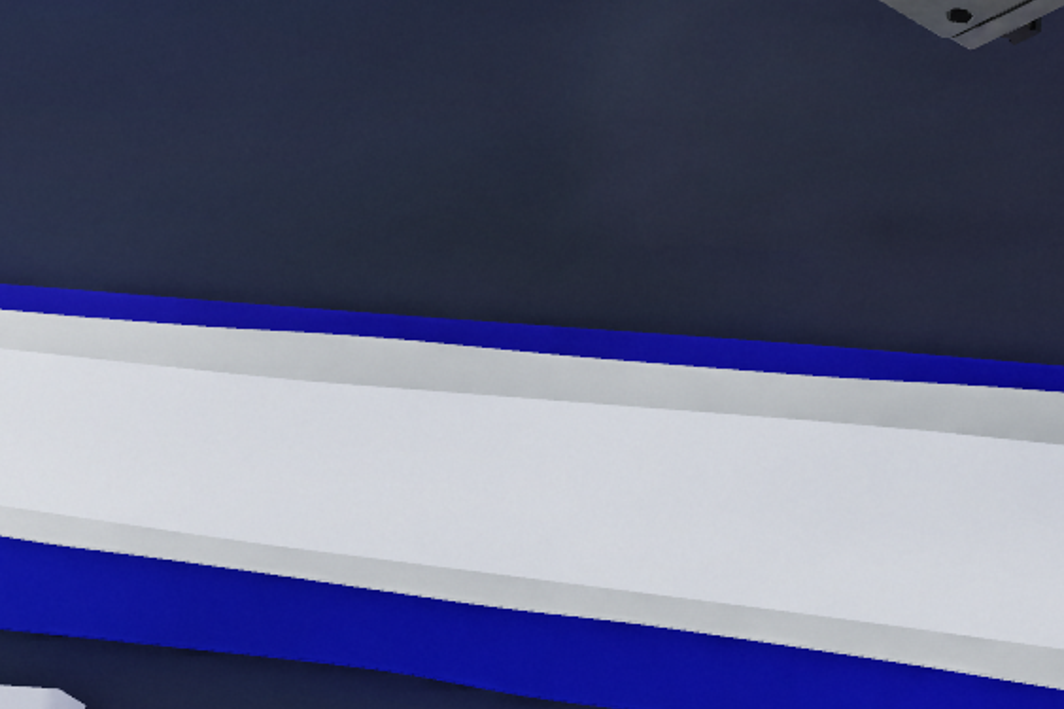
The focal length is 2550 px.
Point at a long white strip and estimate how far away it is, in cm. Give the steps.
Position in the image: (571, 479)
Endpoints: (624, 589), (644, 408)
Size in pixels = √((644 − 624)² + (589 − 408)²) = 182 px
Real size ≈ 4.6 cm
Distance from the camera = focal length × real size ÷ size in pixels = 2550 × 4.6 ÷ 182 = 64.5 cm
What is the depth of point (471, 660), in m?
0.617
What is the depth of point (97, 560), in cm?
65.3
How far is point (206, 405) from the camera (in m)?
0.660
